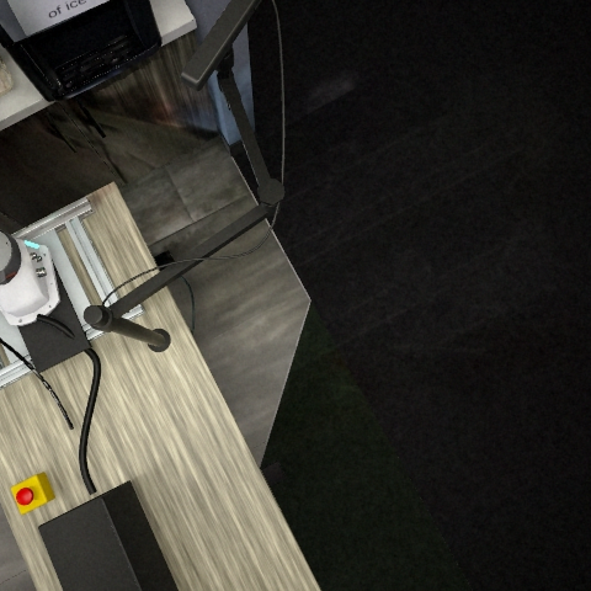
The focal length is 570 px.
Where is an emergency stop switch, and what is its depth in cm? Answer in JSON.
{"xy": [30, 495], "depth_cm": 130.6}
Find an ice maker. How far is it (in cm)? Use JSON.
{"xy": [85, 54], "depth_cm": 153.5}
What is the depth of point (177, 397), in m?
1.397
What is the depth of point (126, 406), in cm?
140.3
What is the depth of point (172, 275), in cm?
95.9
